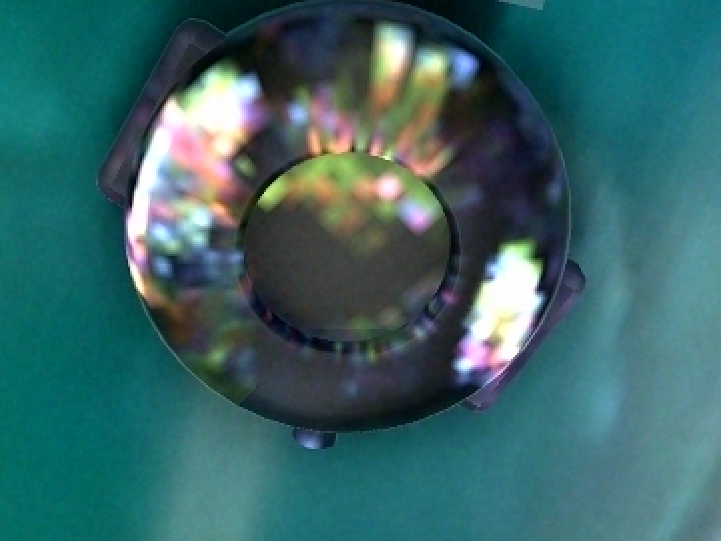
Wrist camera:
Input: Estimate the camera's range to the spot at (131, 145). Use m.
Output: around 0.102 m
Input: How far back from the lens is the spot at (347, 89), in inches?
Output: around 3.8 in
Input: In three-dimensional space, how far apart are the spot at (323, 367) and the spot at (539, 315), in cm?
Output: around 2.3 cm
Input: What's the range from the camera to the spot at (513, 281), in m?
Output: around 0.103 m
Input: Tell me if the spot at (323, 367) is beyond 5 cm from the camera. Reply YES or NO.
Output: YES
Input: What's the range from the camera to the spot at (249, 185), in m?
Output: around 0.098 m
